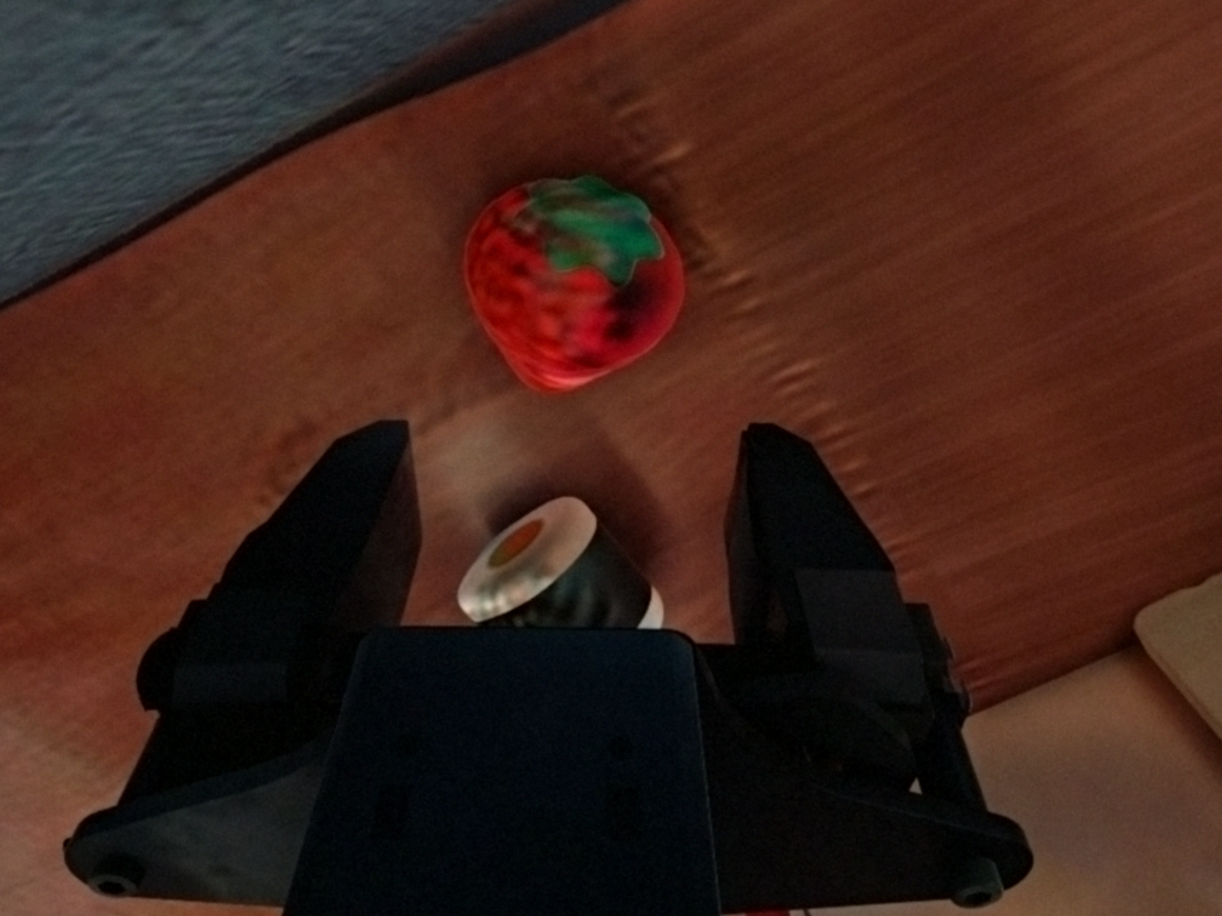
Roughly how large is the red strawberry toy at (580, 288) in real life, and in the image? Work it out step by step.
Real size ≈ 4.1 cm
Endpoints: (521, 185), (624, 364)
Size in the image = √((624 − 521)² + (364 − 185)²) = 207 px
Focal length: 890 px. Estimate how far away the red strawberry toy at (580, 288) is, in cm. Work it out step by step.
Depth = focal length × real size ÷ size in the image = 890 × 4.1 ÷ 207 = 17.6 cm
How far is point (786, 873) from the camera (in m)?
0.10
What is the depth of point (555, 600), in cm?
18.6
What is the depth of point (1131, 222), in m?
0.19
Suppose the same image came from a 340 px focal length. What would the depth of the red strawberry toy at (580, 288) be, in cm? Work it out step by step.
Depth = focal length × real size ÷ size in the image = 340 × 4.1 ÷ 207 = 6.7 cm
